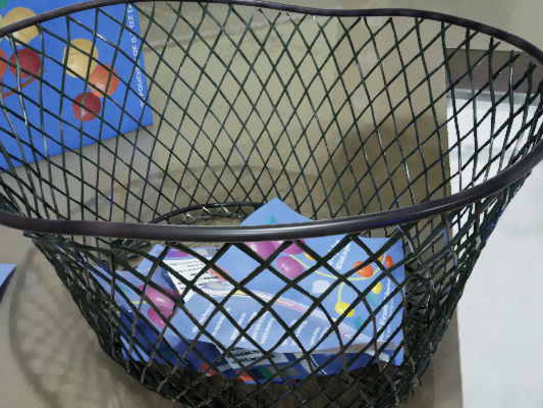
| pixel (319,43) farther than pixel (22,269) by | 254 millimeters. |
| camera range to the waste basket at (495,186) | 121 millimeters. |
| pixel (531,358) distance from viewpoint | 714 millimeters. |
